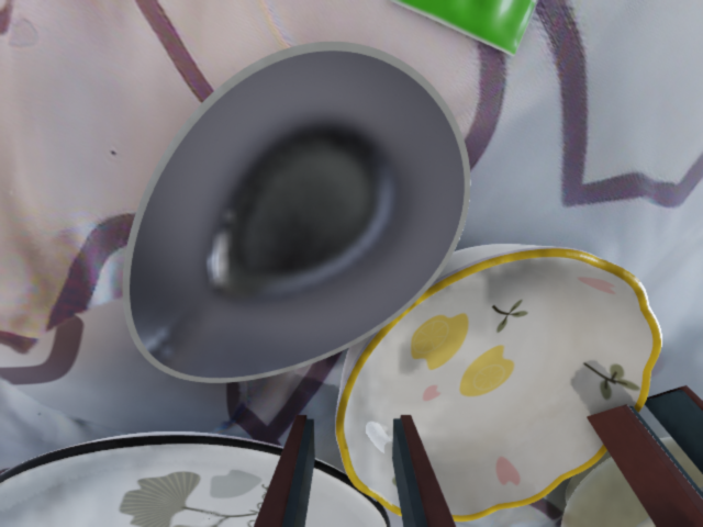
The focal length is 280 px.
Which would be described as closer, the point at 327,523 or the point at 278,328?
the point at 278,328

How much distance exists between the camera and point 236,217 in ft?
0.392

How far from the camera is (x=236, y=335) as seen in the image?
0.363 feet

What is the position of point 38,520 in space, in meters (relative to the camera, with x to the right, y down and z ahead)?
(-0.148, 0.122, 0.131)

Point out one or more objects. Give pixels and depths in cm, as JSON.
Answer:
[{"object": "grey oval bowl", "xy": [226, 235], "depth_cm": 12.0}]

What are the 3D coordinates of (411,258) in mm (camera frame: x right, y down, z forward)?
(23, -2, 105)

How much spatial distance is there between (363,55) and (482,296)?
0.119 meters

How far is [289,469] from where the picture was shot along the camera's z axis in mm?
87

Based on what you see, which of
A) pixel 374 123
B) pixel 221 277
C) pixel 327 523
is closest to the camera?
pixel 374 123

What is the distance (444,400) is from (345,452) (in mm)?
73

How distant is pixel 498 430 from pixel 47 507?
0.237 m

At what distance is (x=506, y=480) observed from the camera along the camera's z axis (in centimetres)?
15.6

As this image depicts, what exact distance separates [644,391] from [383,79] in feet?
0.589

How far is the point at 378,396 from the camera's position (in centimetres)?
15.3

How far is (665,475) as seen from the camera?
111mm

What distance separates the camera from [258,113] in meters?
0.087

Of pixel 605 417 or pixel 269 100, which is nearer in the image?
pixel 269 100

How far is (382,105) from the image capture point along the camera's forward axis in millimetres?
90
